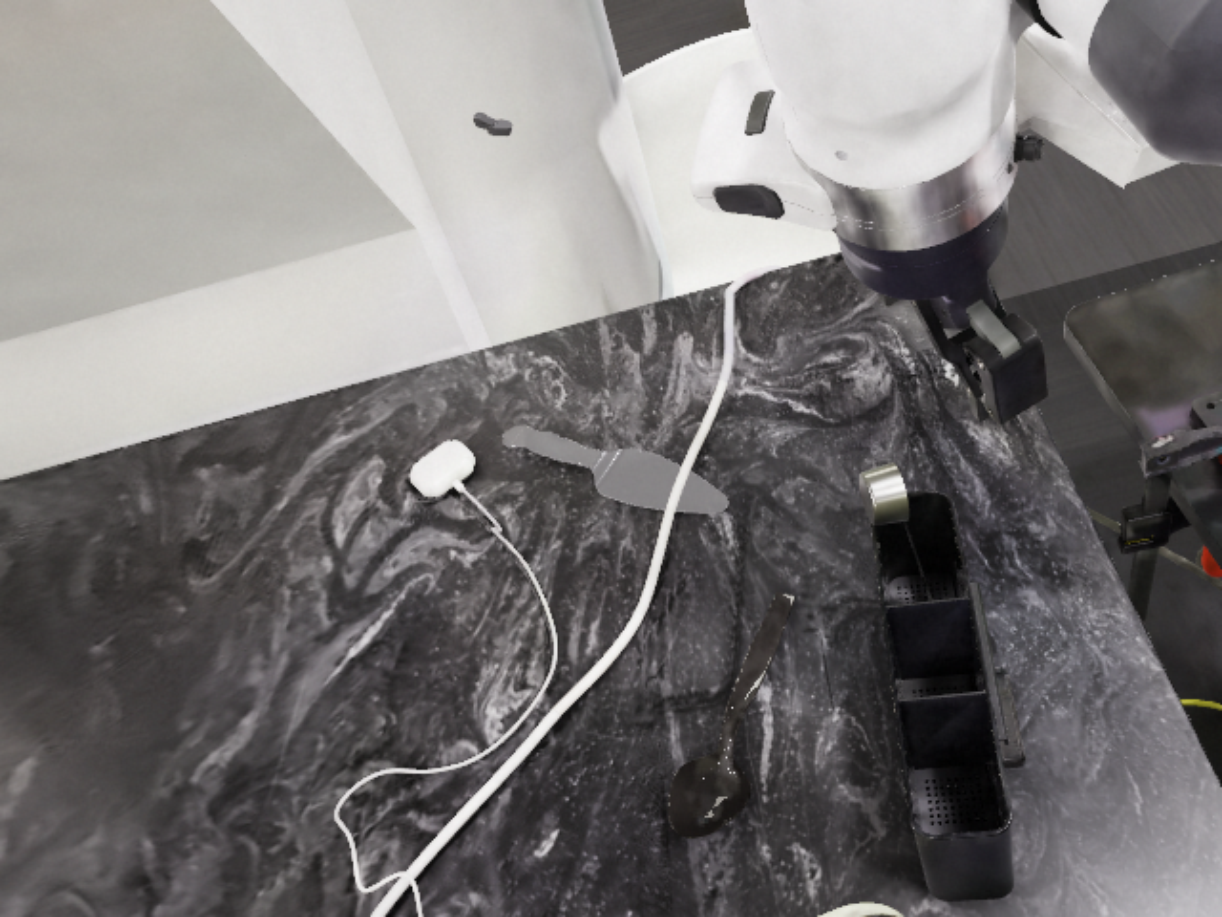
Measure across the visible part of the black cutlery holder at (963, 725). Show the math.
True span ~ 28.2 cm
Opposite edges: (926, 489), (981, 899)
Span in the image = sqrt((981 - 926)**2 + (899 - 489)**2) = 414 px
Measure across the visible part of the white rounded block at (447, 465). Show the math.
True span ~ 6.0 cm
Opposite edges: (421, 492), (467, 447)
Span in the image = sqrt((467 - 421)**2 + (492 - 447)**2) = 64 px
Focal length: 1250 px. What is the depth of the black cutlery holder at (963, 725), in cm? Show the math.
Depth = focal length * true span / span in the image = 1250 * 28.2 / 414 = 85.1 cm
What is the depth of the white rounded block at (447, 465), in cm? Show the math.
Depth = focal length * true span / span in the image = 1250 * 6.0 / 64 = 117.2 cm
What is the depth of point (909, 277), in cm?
53.4
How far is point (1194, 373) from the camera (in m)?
1.041
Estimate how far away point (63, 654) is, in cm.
115.1
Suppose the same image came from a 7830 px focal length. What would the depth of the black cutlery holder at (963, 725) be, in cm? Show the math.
Depth = focal length * true span / span in the image = 7830 * 28.2 / 414 = 533.3 cm
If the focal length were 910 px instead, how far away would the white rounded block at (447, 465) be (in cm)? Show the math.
Depth = focal length * true span / span in the image = 910 * 6.0 / 64 = 85.3 cm
